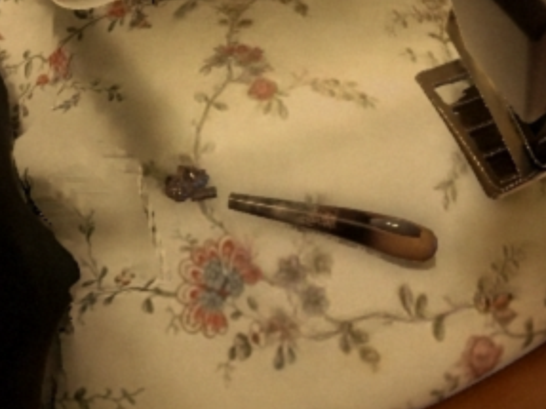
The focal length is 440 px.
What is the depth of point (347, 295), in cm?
17.5
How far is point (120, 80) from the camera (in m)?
0.23
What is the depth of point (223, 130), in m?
0.20
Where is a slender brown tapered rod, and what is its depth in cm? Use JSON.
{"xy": [415, 240], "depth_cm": 16.4}
